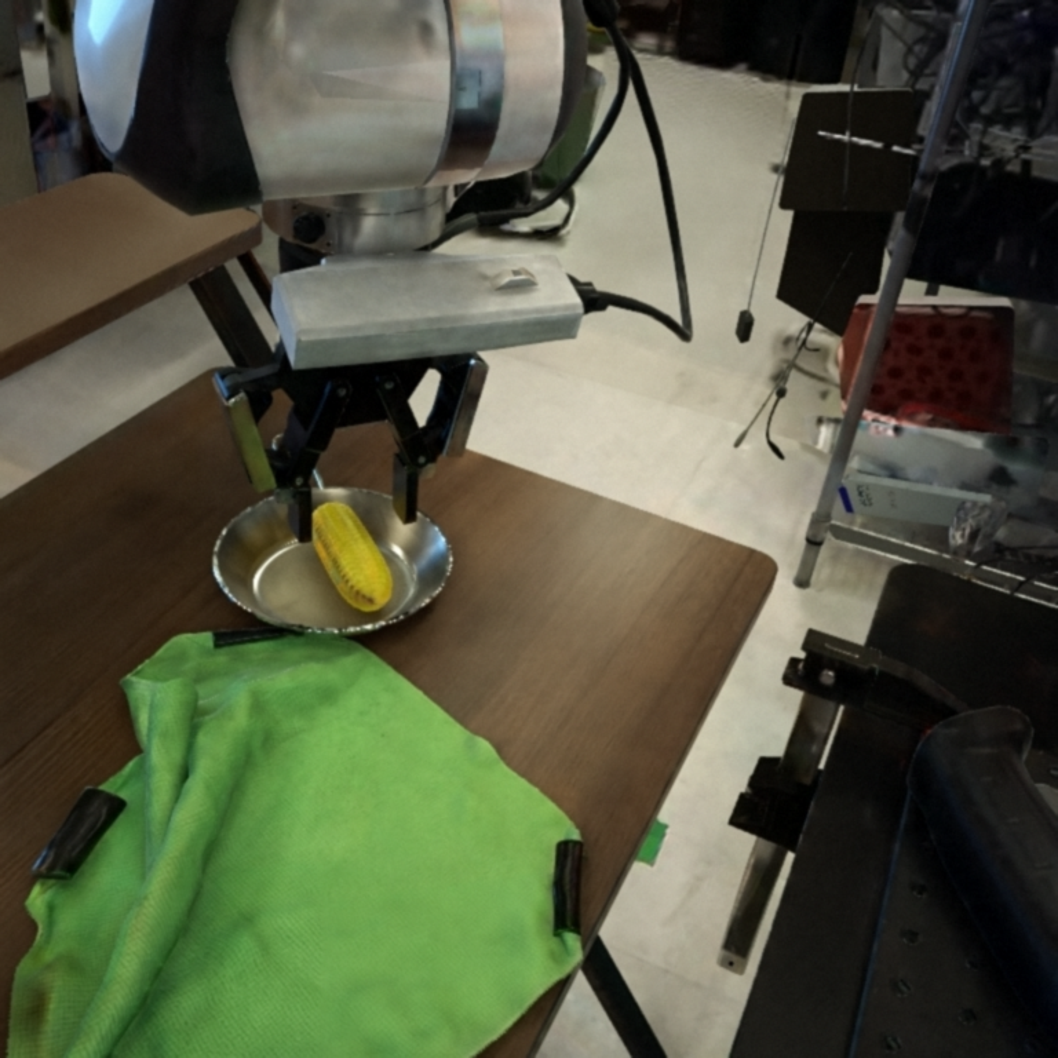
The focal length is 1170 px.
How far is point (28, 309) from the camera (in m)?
0.664
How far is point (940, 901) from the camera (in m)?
0.485
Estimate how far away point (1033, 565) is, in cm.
203.7
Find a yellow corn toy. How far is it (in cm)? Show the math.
Position in the image: (349, 565)
Opposite edges: (328, 570), (374, 542)
Size in pixels = √((374 - 328)² + (570 - 542)²) = 54 px
Physical size ≈ 3.1 cm
Depth = focal length · physical size / size in pixels = 1170 · 3.1 / 54 = 67.2 cm
